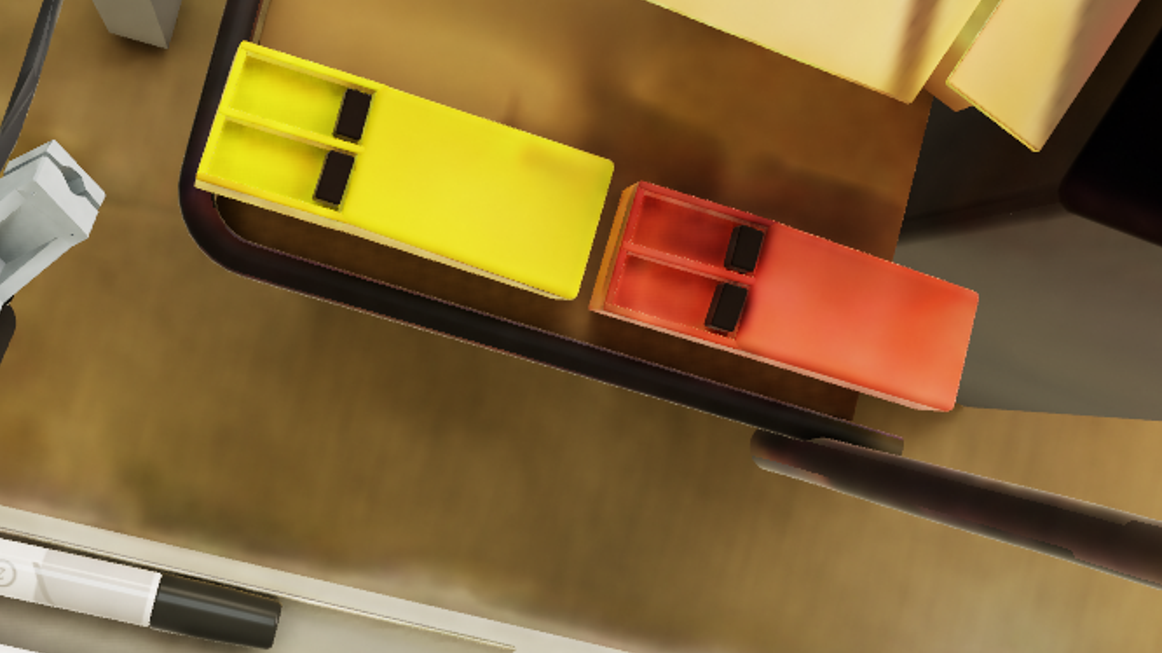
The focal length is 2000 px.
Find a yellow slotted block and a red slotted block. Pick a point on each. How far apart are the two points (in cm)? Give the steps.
Yellow slotted block: pixel (288, 161), depth: about 69.6 cm
Red slotted block: pixel (653, 281), depth: about 73.2 cm
Offset in the image plane: about 13.3 cm
Depth offset = 73.2 - 69.6 = 3.6 cm
Total distance = sqrt(offset in the image plane^2 + depth offset^2) = sqrt(13.3^2 + 3.6^2) = 13.8 cm
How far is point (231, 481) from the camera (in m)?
1.438
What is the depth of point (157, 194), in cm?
143.0
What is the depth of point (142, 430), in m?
1.426
